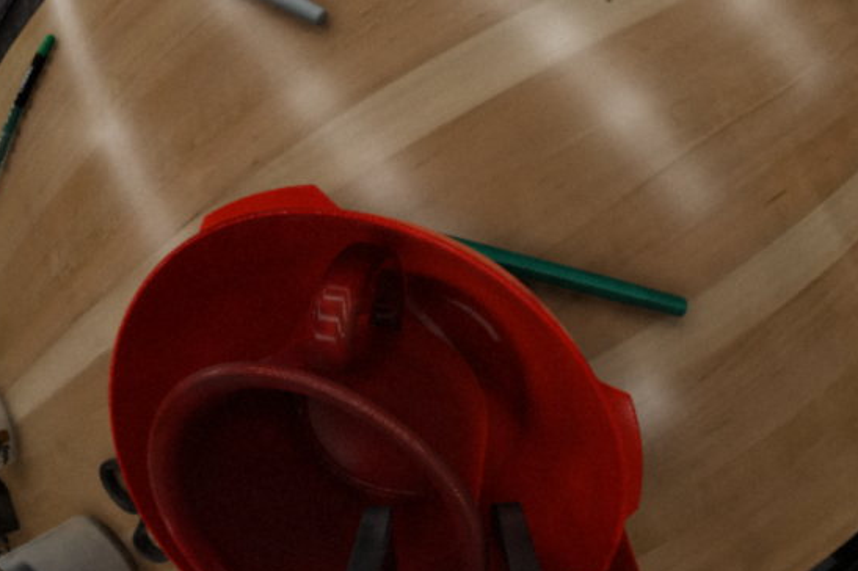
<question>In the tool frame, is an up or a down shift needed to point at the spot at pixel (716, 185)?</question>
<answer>up</answer>
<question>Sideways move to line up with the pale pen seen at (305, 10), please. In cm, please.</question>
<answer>left: 5.7</answer>
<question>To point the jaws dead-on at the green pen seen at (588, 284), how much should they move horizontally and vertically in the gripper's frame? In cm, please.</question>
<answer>right: 5.1, up: 5.5</answer>
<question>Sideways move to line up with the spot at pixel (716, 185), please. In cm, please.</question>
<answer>right: 10.7</answer>
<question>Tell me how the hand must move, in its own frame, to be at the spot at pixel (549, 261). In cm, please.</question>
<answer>right: 3.9, up: 6.3, forward: 6.3</answer>
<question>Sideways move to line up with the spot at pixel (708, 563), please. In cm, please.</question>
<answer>right: 13.2</answer>
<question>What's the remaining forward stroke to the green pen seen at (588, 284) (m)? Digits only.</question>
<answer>0.056</answer>
